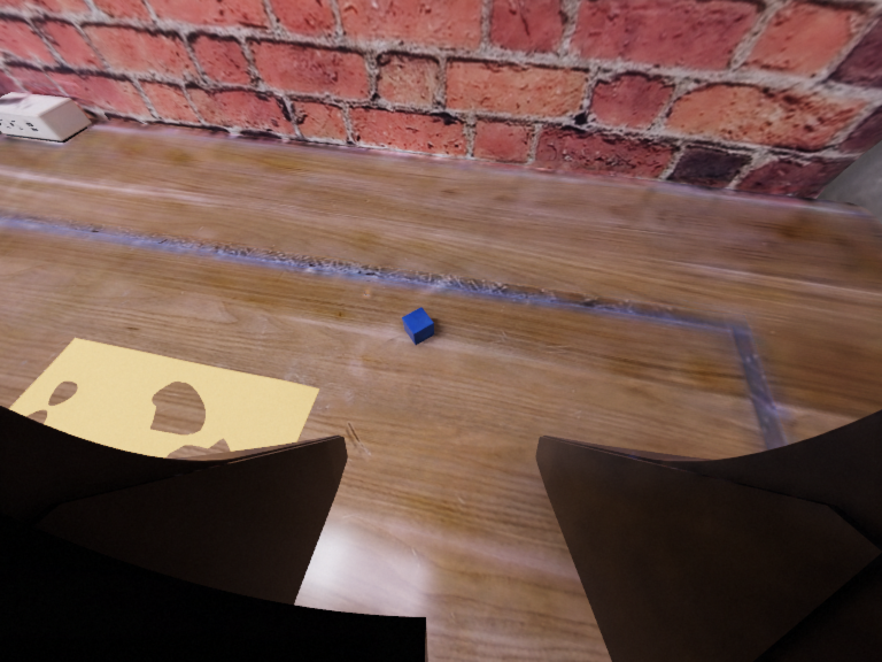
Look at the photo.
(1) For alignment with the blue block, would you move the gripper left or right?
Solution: Left
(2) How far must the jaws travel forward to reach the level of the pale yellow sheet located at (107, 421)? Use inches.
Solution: 5.8in
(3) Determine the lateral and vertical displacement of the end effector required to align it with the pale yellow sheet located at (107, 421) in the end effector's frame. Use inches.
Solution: 12.9in to the left, 5.1in down
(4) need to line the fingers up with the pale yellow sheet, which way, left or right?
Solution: Left
